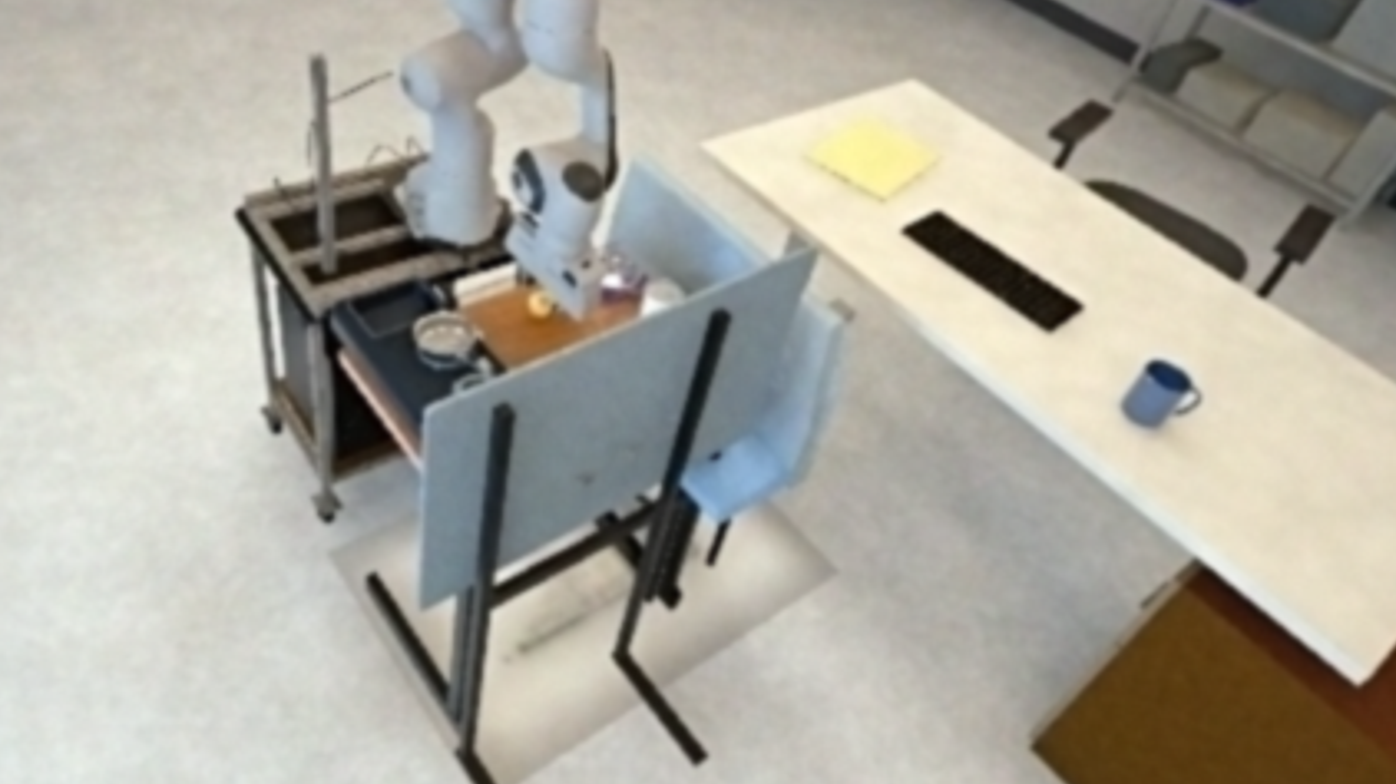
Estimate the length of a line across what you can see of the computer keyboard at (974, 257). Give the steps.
Real size: about 35.0 cm
Edge pixels: (920, 221), (1068, 320)
Apparent size = sqrt((1068 - 920)^2 + (320 - 221)^2) = 178 px
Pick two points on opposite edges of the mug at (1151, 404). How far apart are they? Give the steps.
Real size: about 12.2 cm
Edge pixels: (1133, 423), (1184, 372)
Apparent size = sqrt((1184 - 1133)^2 + (423 - 372)^2) = 72 px
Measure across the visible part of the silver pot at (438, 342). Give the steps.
Real size: about 10.0 cm
Edge pixels: (413, 337), (476, 337)
Apparent size = 476 - 413 = 63 px
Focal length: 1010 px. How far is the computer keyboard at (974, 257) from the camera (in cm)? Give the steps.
Distance from the camera = focal length * real size / apparent size = 1010 * 35.0 / 178 = 198.6 cm
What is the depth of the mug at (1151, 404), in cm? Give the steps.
Distance from the camera = focal length * real size / apparent size = 1010 * 12.2 / 72 = 171.1 cm
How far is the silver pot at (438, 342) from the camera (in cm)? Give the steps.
Distance from the camera = focal length * real size / apparent size = 1010 * 10.0 / 63 = 160.3 cm
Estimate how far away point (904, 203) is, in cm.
216.8
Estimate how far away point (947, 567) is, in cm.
237.9
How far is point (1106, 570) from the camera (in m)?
2.444
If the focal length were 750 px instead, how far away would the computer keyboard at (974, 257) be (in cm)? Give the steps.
Distance from the camera = focal length * real size / apparent size = 750 * 35.0 / 178 = 147.5 cm
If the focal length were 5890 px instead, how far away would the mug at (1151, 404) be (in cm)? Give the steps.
Distance from the camera = focal length * real size / apparent size = 5890 * 12.2 / 72 = 998.0 cm
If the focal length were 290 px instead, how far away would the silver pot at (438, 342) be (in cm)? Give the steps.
Distance from the camera = focal length * real size / apparent size = 290 * 10.0 / 63 = 46.0 cm
